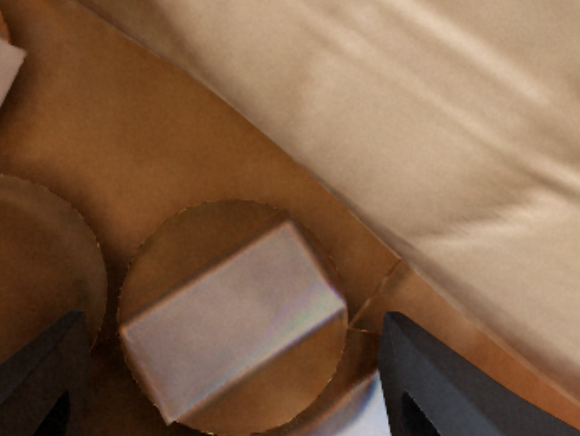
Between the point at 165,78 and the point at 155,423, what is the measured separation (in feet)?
0.261

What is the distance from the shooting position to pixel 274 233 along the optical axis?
13.0 cm

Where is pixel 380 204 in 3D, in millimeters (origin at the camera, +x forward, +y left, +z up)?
(92, -14, 3)

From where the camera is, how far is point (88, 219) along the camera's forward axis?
0.423 ft

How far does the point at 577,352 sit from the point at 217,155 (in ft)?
0.268

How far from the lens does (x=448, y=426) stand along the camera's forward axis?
8.8cm

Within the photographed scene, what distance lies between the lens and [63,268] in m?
0.117

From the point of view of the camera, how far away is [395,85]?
0.054m

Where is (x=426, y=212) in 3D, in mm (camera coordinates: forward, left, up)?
(80, -18, 1)

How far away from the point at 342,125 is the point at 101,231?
0.268ft

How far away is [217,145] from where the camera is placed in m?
0.136

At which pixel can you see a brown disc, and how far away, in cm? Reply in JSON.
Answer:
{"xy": [242, 297], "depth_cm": 12.5}

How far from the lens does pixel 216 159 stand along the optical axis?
5.35 inches

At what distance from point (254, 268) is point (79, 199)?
45 millimetres

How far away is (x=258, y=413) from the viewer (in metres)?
0.119
